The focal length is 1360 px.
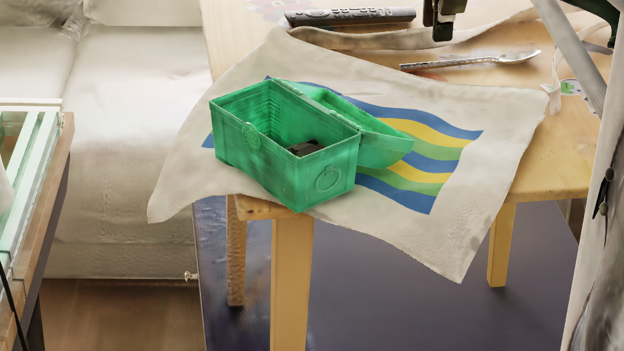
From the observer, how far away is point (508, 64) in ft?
4.99

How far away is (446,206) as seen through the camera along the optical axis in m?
1.26

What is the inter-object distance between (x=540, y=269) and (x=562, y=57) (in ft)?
2.07

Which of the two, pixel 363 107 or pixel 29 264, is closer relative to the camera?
pixel 363 107

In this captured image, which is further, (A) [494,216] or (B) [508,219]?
(B) [508,219]

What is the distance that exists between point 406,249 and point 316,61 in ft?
1.08

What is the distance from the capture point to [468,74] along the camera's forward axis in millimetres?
1500

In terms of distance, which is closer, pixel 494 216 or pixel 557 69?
pixel 494 216

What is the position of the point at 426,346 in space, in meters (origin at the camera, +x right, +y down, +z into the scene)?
(0.162, 0.241, 1.916)

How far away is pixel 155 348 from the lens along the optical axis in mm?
2594

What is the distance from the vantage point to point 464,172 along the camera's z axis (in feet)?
4.28

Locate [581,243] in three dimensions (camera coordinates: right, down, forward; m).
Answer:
(0.207, 0.052, 1.041)

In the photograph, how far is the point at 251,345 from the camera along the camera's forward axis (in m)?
1.91

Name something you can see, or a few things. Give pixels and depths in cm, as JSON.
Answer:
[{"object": "black remote control", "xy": [385, 17], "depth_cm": 159.1}, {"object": "spoon", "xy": [522, 55], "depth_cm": 153.4}]

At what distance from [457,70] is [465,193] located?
10.55 inches

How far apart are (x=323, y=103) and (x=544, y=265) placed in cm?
80.7

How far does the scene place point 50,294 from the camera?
274.0cm

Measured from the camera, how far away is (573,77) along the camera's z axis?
1496 mm
